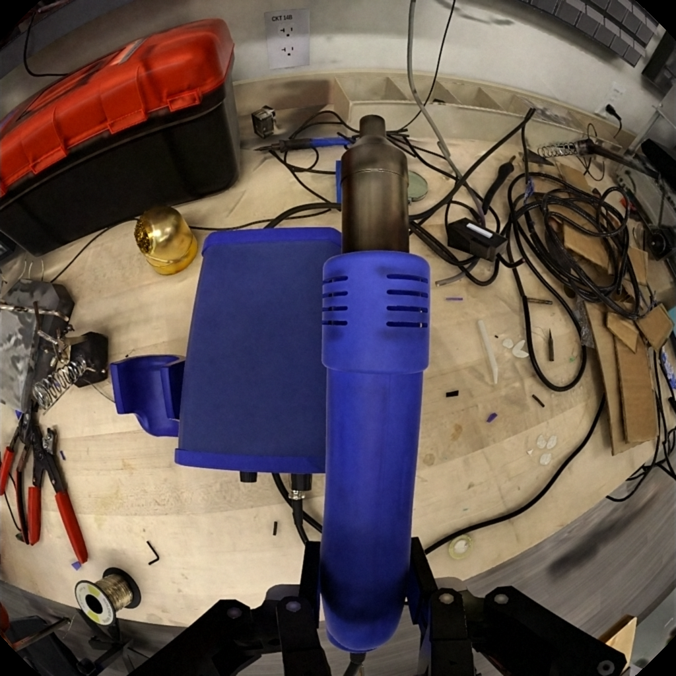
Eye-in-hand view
the camera and the heat gun at (363, 399) less than 20 centimetres apart?
[a] Yes
[b] No
Answer: [a] Yes
the camera and the brass tip cleaner at (169, 232) less than 40 centimetres apart?
[a] Yes
[b] No
Answer: [a] Yes
the camera and the blue soldering iron at (334, 141) less than 80 centimetres apart?
[a] No
[b] Yes
Answer: [b] Yes
the camera and the spot at (326, 152) less than 80 centimetres apart?
[a] Yes
[b] No
Answer: [a] Yes
the camera and the spot at (157, 558) less than 10 centimetres apart?
[a] Yes
[b] No
Answer: [b] No
the camera and the spot at (392, 485) less than 4 centimetres apart?
[a] No
[b] Yes
Answer: [a] No
